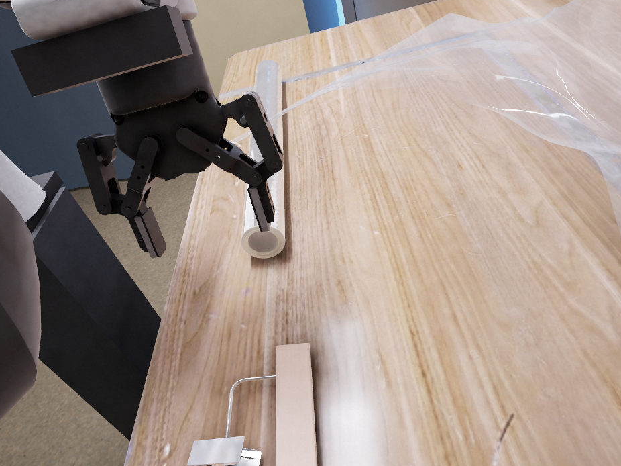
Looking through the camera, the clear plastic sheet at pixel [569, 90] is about 45.2 centimeters away.
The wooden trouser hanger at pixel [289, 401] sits 33.7 centimeters from the camera.
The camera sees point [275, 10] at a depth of 198.0 centimeters.
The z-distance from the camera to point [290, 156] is 62.1 centimeters.
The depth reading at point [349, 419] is 33.2 centimeters.
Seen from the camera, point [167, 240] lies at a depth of 203.2 centimeters.
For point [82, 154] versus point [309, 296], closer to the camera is point [82, 154].
